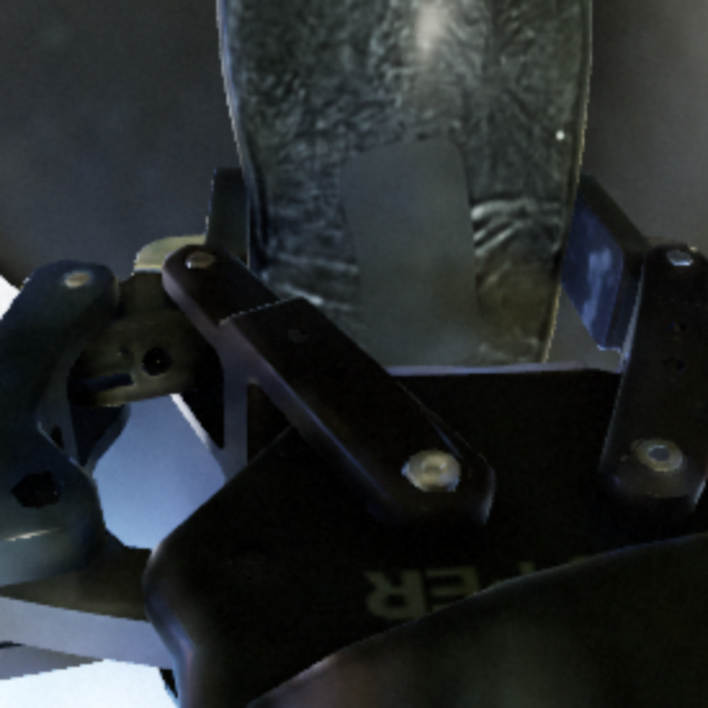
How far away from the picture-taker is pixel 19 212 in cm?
23.6

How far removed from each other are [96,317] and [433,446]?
0.175ft

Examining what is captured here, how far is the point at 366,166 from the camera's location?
144mm

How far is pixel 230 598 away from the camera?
0.074m

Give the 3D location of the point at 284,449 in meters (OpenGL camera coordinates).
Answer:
(-0.008, -0.011, -0.092)

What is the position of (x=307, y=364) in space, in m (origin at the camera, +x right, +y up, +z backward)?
(-0.005, -0.001, -0.094)

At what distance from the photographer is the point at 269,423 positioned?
0.360 ft

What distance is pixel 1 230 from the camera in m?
0.241

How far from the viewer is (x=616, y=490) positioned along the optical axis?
0.083 meters

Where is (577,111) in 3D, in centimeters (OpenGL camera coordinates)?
(4.4, 4.5, -14.6)

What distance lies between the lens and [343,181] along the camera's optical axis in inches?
5.76

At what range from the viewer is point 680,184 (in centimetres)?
20.5

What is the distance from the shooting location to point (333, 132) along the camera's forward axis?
0.463 feet
